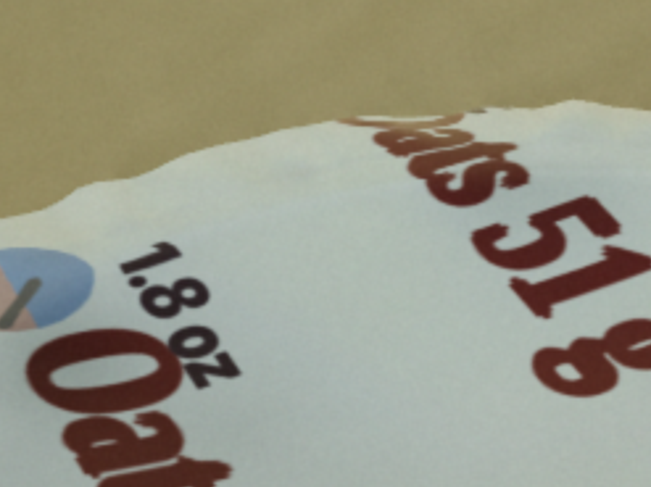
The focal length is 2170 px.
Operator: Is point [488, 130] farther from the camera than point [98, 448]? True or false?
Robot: True
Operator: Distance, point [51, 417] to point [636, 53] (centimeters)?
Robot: 11.2
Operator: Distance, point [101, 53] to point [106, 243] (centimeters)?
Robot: 9.8
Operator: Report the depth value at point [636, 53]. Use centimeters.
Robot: 22.1
